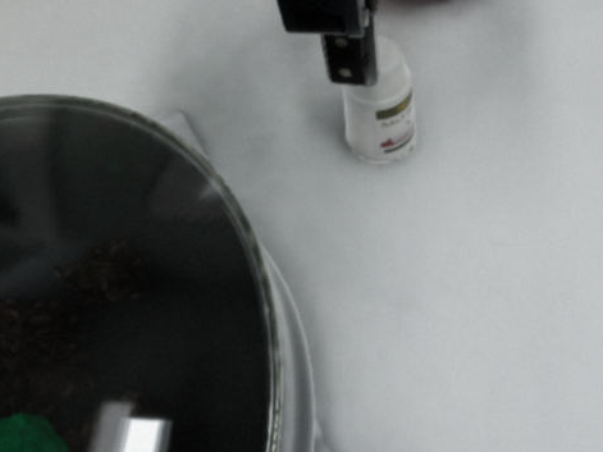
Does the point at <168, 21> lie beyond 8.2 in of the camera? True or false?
true

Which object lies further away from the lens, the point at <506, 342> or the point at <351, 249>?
the point at <351, 249>

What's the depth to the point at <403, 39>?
12.6 in

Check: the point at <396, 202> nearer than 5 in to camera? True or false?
false

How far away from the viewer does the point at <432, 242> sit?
9.8 in

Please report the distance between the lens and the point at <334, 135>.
11.6 in

